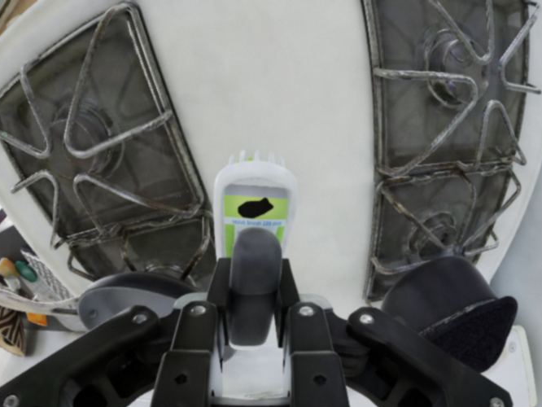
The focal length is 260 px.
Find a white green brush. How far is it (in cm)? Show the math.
Pixel: (271, 207)
Edge pixels: (255, 153), (255, 349)
Apparent size = 349 - 153 = 196 px
Actual size ≈ 9.8 cm
Depth = focal length · actual size / apparent size = 260 · 9.8 / 196 = 13.0 cm
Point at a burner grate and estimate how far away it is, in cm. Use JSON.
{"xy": [469, 183], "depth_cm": 21.3}
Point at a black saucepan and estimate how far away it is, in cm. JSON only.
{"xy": [417, 301], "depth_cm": 24.3}
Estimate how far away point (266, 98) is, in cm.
19.8
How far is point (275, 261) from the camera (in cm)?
8.9
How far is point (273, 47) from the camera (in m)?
0.169
